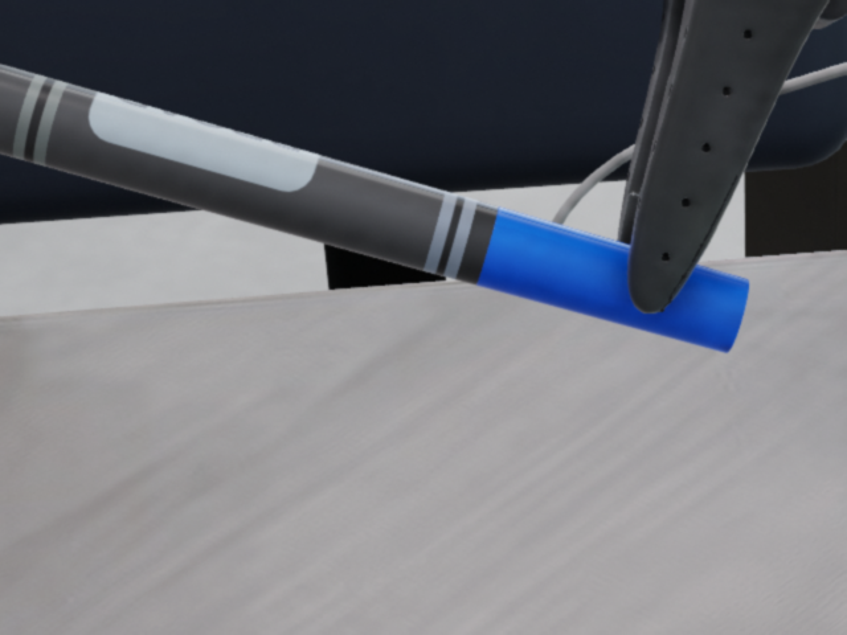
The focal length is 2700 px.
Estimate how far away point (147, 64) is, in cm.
125.1
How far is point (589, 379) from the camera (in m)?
0.738
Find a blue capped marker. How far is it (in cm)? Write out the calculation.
Location: (122, 140)
Edges: (227, 216), (250, 135)
Size in pixels = sqrt((250 - 227)^2 + (216 - 135)^2) = 84 px
Actual size ≈ 1.4 cm
Depth = focal length * actual size / size in pixels = 2700 * 1.4 / 84 = 45.0 cm
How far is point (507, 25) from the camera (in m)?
1.241
